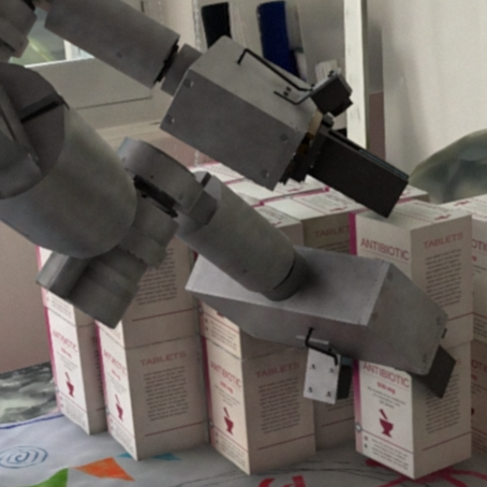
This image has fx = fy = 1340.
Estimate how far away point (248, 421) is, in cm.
100.1
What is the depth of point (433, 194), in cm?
130.6
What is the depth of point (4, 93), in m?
0.58
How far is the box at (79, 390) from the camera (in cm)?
112.1
